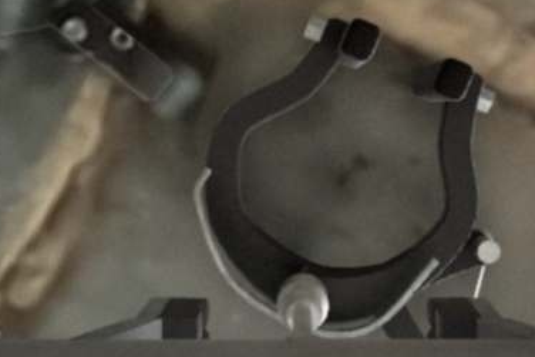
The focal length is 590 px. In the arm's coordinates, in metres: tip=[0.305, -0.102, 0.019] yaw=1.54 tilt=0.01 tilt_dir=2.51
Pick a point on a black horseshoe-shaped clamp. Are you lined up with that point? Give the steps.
Black horseshoe-shaped clamp: at (448, 246)
Where the gripper would land: (315, 270)
Offset right in the picture ≈ 0.046 m
Offset up in the picture ≈ 0.008 m
Picture right, in the arm's axes = (cos(yaw), sin(yaw)) = (cos(1.54), sin(1.54)) = (0.031, 1.000)
Picture up, in the arm's axes = (-sin(yaw), cos(yaw)) = (-1.000, 0.031)
Move = offset right * picture right + offset up * picture up = 0.046 * (0.031, 1.000) + 0.008 * (-1.000, 0.031) = (-0.007, 0.046) m
Target = tip + move = (0.305, -0.102) + (-0.007, 0.046) = (0.298, -0.056) m
Length of the move = sqrt((-0.007)^2 + 0.046^2) = 0.047 m
Lined up (within 0.02 m)? 0.047 >= 0.02, so no
